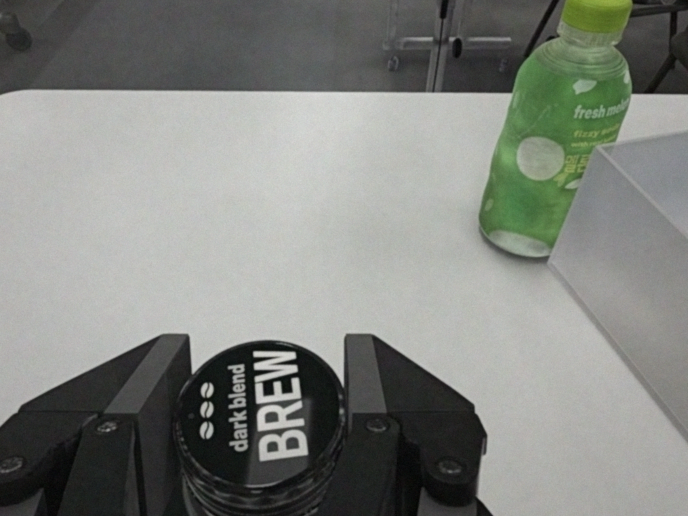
1. Which one is closer up, the green bottle @ column 554, row 112 or the point at column 127, row 224? Tell me briefly.
Going with the green bottle @ column 554, row 112.
2. Report the point-to-point distance between the point at column 3, row 413 and the green bottle @ column 554, row 112. Tell me briefly.
Around 323 millimetres, point to point.
3. how far is it the point at column 237, row 359 to the point at column 201, row 348
Tell me briefly.
195 millimetres or so.
4. Let me know how far beyond the point at column 210, row 447 the point at column 485, row 470 sits along the viewing direction. Tell me briefly.
Approximately 154 millimetres.
5. Figure out whether the point at column 237, row 359 or the point at column 3, row 413 is nearer the camera. Answer in a sentence.
The closer one is the point at column 237, row 359.
6. Camera distance of the point at column 579, row 458? Tell me briefly.
Roughly 270 millimetres.
7. Q: distance between the point at column 210, row 447 and the point at column 579, row 458? Tell me briefly.
Estimated: 219 millimetres.
